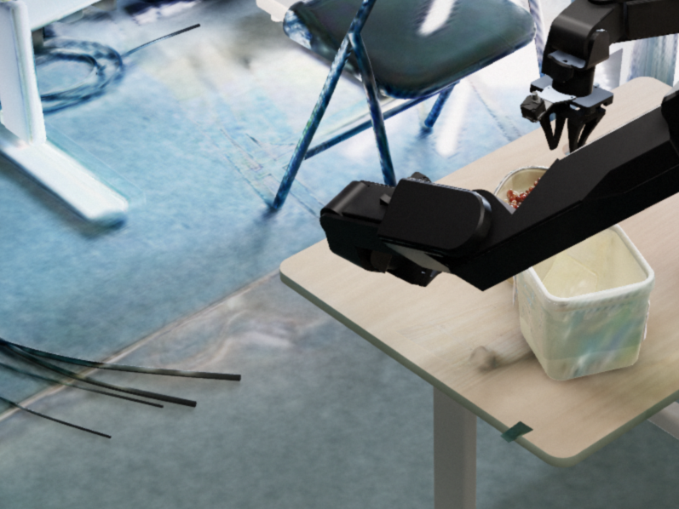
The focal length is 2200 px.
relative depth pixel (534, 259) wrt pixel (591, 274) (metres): -0.51
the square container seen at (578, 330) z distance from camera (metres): 2.94
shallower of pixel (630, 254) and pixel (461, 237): pixel (461, 237)
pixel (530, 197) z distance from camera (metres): 2.54
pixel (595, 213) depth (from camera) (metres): 2.50
